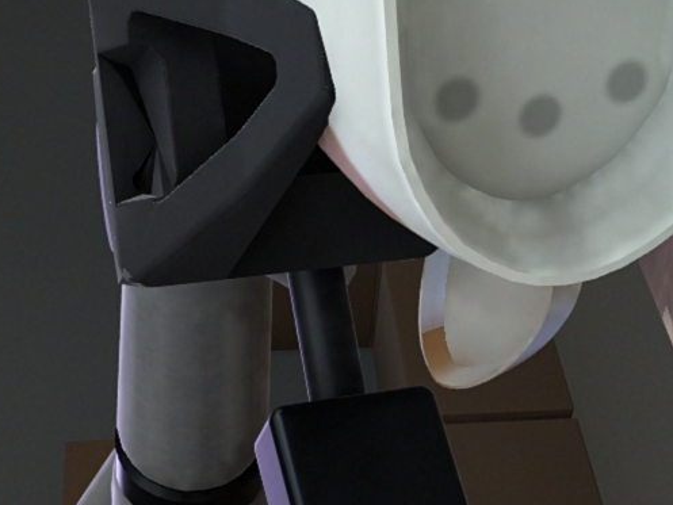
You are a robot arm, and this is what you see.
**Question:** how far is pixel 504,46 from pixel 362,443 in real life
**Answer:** 125 millimeters

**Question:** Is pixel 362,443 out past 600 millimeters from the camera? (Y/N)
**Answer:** N

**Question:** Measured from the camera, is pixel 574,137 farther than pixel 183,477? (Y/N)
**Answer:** N

